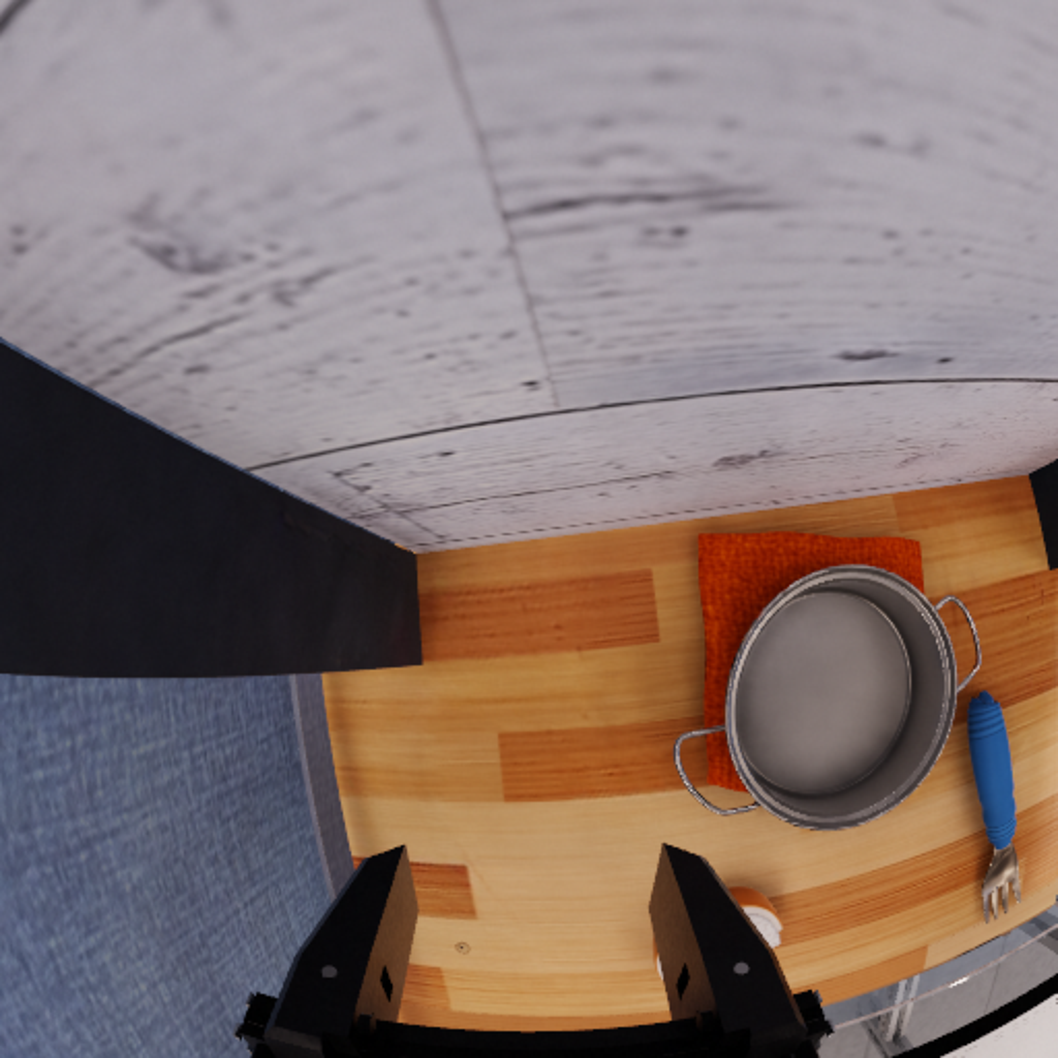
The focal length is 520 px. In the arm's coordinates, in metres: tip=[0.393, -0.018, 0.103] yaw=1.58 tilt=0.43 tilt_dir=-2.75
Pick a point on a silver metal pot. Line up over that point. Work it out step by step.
Silver metal pot: pixel (848, 637)
Spot straight below the gripper: (576, 771)
Gap right in the image: about 0.122 m
Gap up in the image: about 0.054 m
Image right, in the arm's axes = (cos(yaw), sin(yaw)) = (cos(1.58), sin(1.58)) = (-0.009, 1.000)
Image up, in the arm's axes = (-sin(yaw), cos(yaw)) = (-1.000, -0.009)
Move = gap right * image right + gap up * image up = 0.122 * (-0.009, 1.000) + 0.054 * (-1.000, -0.009) = (-0.055, 0.122) m
Target = tip + move = (0.393, -0.018) + (-0.055, 0.122) = (0.338, 0.104) m
Distance to move = sqrt((-0.055)^2 + 0.122^2) = 0.134 m
Lined up already (within 0.02 m)? 0.134 >= 0.02, so no
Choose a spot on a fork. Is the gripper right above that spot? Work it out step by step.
Fork: pixel (980, 711)
Spot straight below the gripper: (576, 771)
Gap right in the image: about 0.195 m
Gap up in the image: about 0.011 m
Image right, in the arm's axes = (cos(yaw), sin(yaw)) = (cos(1.58), sin(1.58)) = (-0.009, 1.000)
Image up, in the arm's axes = (-sin(yaw), cos(yaw)) = (-1.000, -0.009)
Move = gap right * image right + gap up * image up = 0.195 * (-0.009, 1.000) + 0.011 * (-1.000, -0.009) = (-0.013, 0.195) m
Target = tip + move = (0.393, -0.018) + (-0.013, 0.195) = (0.380, 0.177) m
Distance to move = sqrt((-0.013)^2 + 0.195^2) = 0.195 m
Lined up (within 0.02 m)? 0.195 >= 0.02, so no
